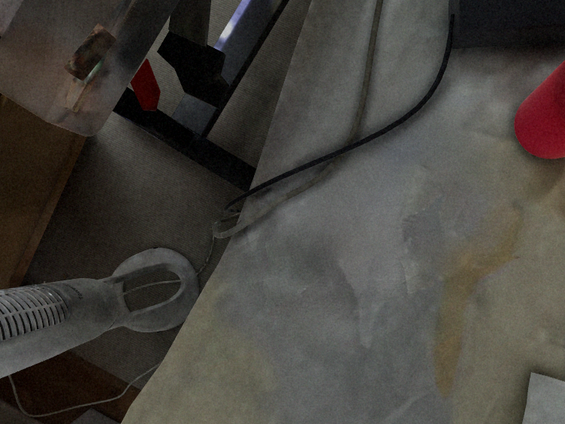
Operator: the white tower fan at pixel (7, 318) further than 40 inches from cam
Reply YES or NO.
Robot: NO
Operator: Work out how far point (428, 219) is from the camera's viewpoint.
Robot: 0.272 metres
